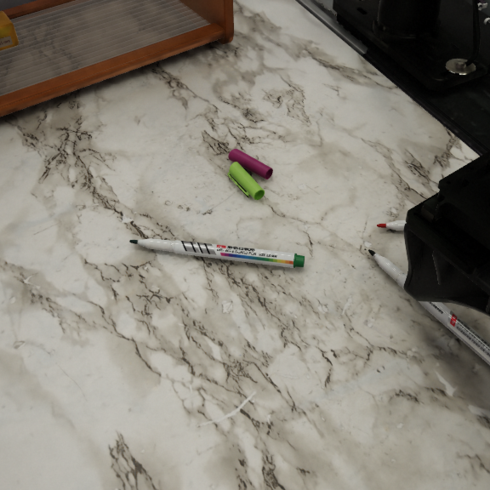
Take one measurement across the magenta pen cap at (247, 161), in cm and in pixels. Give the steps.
True span ~ 4.3 cm
Edges: (229, 152), (272, 175)
Apparent span = sqrt((272 - 229)**2 + (175 - 152)**2) = 49 px
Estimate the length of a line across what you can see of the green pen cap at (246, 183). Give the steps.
True span ~ 4.1 cm
Edges: (229, 166), (261, 198)
Apparent span = sqrt((261 - 229)**2 + (198 - 166)**2) = 45 px
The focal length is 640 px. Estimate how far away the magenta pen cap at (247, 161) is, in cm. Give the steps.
Depth = focal length * true span / apparent span = 640 * 4.3 / 49 = 56.2 cm
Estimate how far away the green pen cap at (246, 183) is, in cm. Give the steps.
Depth = focal length * true span / apparent span = 640 * 4.1 / 45 = 58.3 cm
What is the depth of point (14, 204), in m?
0.535
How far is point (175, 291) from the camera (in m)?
0.469
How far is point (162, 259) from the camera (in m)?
0.492
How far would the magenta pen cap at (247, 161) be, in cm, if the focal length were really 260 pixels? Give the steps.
Depth = focal length * true span / apparent span = 260 * 4.3 / 49 = 22.8 cm
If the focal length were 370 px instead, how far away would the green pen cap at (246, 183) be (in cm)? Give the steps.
Depth = focal length * true span / apparent span = 370 * 4.1 / 45 = 33.7 cm
